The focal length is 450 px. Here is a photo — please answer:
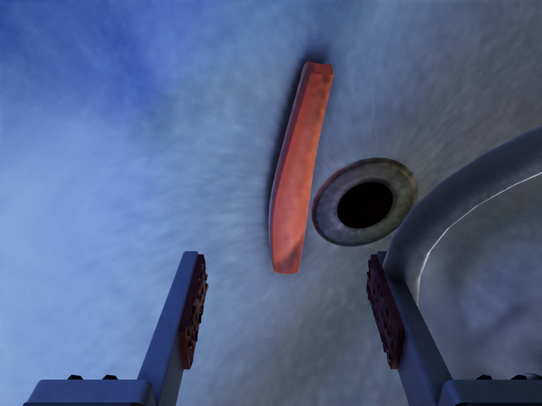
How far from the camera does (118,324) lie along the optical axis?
9.71 inches

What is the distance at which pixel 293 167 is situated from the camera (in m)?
0.215

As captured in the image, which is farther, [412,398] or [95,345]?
[95,345]

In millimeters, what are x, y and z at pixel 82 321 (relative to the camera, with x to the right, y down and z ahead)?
(-98, 61, 231)

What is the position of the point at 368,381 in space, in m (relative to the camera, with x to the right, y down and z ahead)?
(0.061, 0.111, 0.278)

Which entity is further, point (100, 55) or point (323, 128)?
point (323, 128)

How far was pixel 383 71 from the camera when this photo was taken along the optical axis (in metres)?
0.209

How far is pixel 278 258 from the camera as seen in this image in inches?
9.98

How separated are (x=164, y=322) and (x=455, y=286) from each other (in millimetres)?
192

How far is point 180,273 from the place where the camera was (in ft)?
0.499

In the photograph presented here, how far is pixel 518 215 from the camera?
243mm

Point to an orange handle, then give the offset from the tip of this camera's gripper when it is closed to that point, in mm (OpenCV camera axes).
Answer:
[307, 112], offset (10, -66, 30)

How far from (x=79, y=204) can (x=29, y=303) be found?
0.182ft

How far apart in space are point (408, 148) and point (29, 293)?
7.92 inches

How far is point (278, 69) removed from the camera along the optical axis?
0.195 meters

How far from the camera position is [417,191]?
0.852 ft

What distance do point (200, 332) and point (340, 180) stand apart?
0.127 meters

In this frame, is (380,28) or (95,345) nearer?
(380,28)
